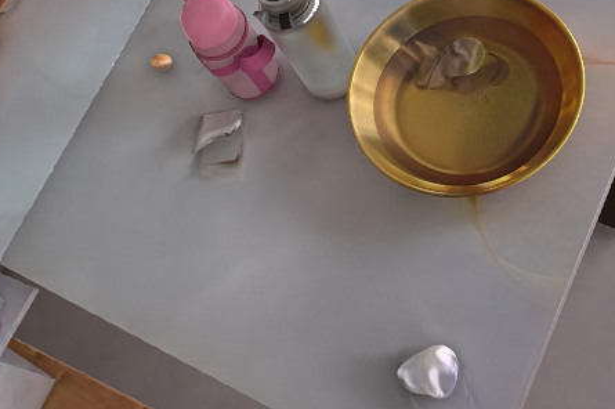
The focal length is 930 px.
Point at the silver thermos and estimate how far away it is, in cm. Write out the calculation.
Pixel: (308, 40)
Edge pixels: (287, 60), (338, 24)
Size in pixels = √((338 - 287)² + (60 - 24)²) = 62 px
Real size ≈ 8.6 cm
Depth = focal length × real size / size in pixels = 930 × 8.6 / 62 = 129.0 cm
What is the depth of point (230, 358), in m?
1.260
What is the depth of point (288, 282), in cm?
127.9
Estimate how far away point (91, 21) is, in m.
1.602
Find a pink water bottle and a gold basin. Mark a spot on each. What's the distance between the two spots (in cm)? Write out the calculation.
Pink water bottle: pixel (250, 57), depth ≈ 129.0 cm
Gold basin: pixel (451, 107), depth ≈ 125.6 cm
Difference in the image plane ≈ 28.1 cm
Depth difference = 129.0 - 125.6 = 3.4 cm
Distance = √(difference in the image plane² + depth difference²) = √(28.1² + 3.4²) = 28.3 cm
